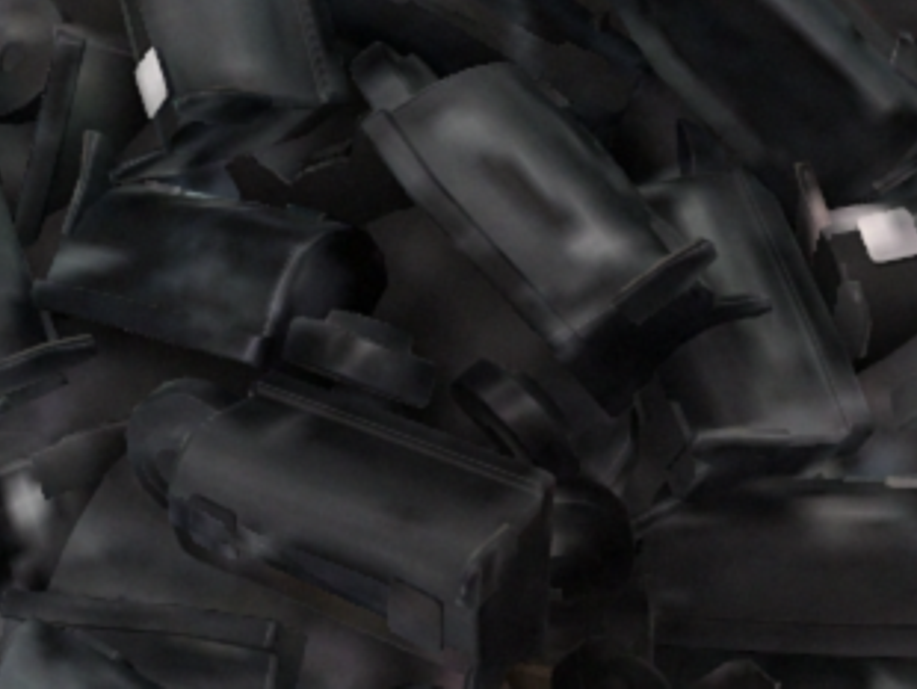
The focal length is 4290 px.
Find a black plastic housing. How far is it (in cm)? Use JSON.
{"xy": [454, 524], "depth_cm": 31.8}
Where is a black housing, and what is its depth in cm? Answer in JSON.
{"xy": [217, 4], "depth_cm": 35.1}
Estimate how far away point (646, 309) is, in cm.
32.9
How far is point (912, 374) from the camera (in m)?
0.333
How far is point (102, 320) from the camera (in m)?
0.347
